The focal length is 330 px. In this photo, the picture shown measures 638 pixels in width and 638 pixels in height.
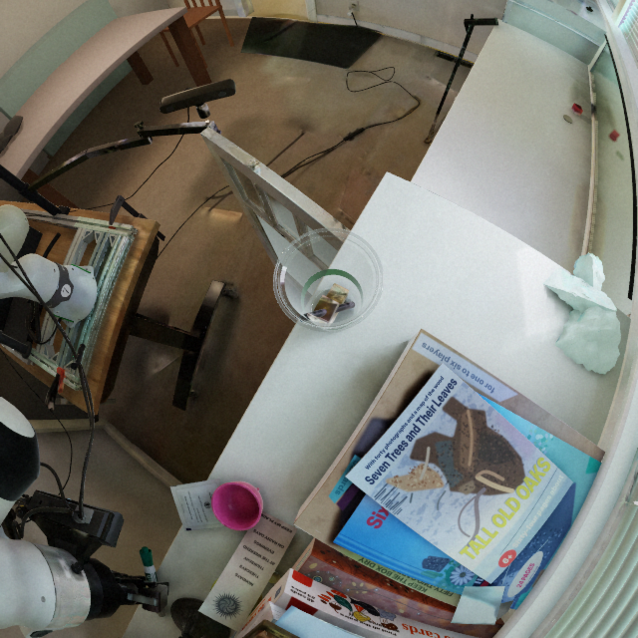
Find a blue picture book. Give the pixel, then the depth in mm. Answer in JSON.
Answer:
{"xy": [433, 568], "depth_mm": 254}

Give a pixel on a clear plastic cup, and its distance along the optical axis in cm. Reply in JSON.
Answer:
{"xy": [305, 261], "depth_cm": 32.0}

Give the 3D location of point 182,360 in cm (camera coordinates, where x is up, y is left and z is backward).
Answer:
(-18.3, 60.1, -135.1)

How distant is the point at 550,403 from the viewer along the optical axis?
1.096 feet

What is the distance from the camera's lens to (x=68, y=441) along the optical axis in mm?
1067

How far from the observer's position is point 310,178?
65.84 inches

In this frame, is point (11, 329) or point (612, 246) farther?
point (11, 329)

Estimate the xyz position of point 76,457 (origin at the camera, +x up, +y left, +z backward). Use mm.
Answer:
(-576, 1013, -1014)

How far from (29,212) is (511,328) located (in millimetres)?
1570

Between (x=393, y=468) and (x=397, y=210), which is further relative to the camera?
(x=397, y=210)

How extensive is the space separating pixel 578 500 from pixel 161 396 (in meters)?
1.635

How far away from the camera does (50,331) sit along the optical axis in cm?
78.5

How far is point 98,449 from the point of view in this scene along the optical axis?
46.91 inches

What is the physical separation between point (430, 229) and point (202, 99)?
1.826 ft

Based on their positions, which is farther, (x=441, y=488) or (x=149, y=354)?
(x=149, y=354)

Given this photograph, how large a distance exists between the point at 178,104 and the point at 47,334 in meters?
0.780

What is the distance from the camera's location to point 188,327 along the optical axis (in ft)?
5.036

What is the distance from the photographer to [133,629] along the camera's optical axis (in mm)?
298

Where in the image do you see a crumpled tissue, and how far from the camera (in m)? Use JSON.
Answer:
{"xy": [599, 355], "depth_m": 0.318}

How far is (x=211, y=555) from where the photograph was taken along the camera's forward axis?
0.330 meters
